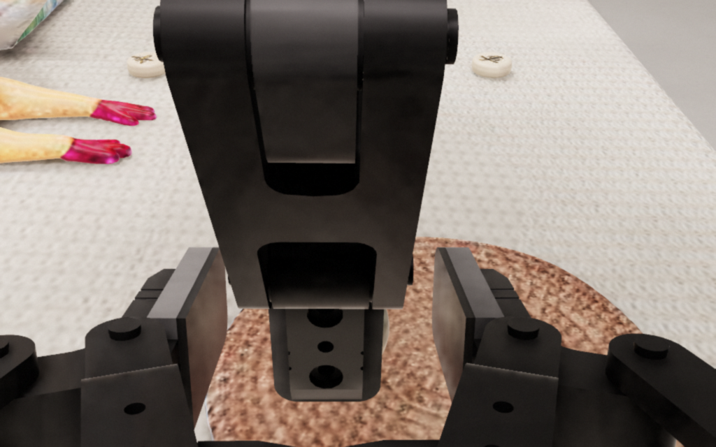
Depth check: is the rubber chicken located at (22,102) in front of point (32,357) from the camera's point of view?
no

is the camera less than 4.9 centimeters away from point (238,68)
no

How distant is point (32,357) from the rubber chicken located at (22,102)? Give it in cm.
33.7 centimeters

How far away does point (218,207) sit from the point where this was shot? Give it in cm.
8.1 centimeters

